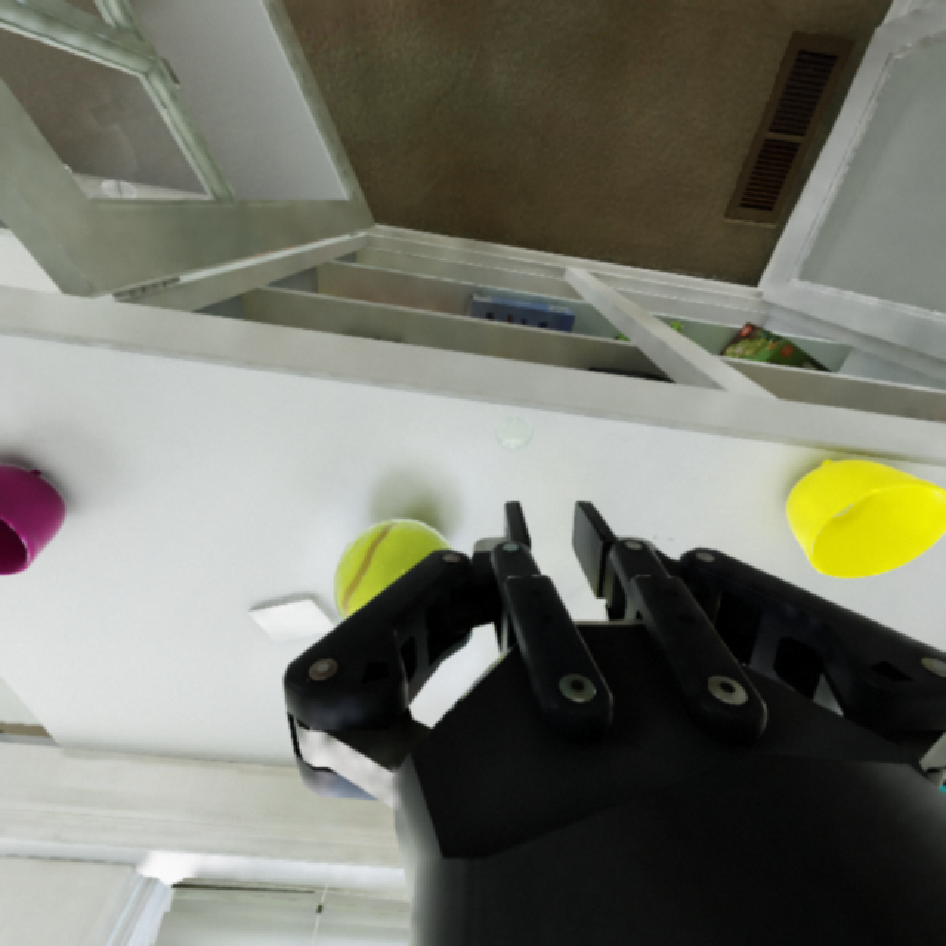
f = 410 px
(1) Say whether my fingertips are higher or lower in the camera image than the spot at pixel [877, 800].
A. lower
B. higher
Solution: B
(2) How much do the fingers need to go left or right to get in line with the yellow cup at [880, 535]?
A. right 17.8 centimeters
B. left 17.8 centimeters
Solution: A
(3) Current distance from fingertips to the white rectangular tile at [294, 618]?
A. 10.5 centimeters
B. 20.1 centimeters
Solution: B
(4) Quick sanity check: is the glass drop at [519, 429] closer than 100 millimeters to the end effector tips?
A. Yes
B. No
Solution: A
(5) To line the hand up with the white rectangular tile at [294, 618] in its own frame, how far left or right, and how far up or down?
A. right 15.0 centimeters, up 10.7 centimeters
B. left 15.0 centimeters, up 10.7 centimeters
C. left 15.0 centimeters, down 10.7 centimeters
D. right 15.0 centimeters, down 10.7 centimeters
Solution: C
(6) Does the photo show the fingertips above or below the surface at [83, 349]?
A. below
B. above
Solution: A
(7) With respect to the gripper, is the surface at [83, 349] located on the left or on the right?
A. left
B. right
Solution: A
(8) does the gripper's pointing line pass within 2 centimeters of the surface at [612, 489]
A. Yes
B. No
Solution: B
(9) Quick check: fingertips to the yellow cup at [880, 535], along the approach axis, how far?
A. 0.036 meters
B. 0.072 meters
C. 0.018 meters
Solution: A
